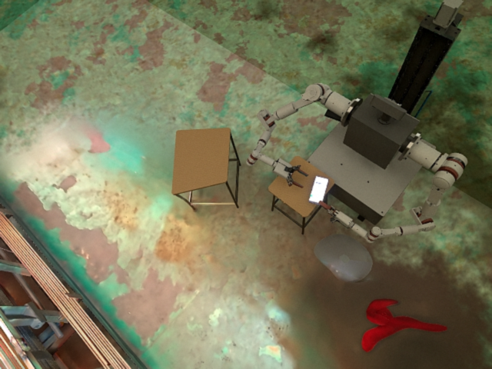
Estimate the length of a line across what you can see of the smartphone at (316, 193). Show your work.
True size ≈ 16.8 cm
Opposite edges: (314, 204), (322, 176)
Apparent size = sqrt((322 - 314)^2 + (204 - 176)^2) = 29 px
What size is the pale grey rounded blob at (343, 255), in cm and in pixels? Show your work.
True size ≈ 33.0 cm
Opposite edges: (325, 237), (364, 276)
Apparent size = sqrt((364 - 325)^2 + (276 - 237)^2) = 55 px
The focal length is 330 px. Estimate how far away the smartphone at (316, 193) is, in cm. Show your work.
Depth = focal length * true size / apparent size = 330 * 16.8 / 29 = 191.2 cm
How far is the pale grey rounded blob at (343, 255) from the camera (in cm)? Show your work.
Depth = focal length * true size / apparent size = 330 * 33.0 / 55 = 198.0 cm
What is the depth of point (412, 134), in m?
2.059
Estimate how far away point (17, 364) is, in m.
1.603
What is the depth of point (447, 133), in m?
2.454
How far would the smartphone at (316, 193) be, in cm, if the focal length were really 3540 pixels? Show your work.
Depth = focal length * true size / apparent size = 3540 * 16.8 / 29 = 2050.8 cm
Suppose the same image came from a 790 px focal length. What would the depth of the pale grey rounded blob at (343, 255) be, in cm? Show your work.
Depth = focal length * true size / apparent size = 790 * 33.0 / 55 = 474.0 cm
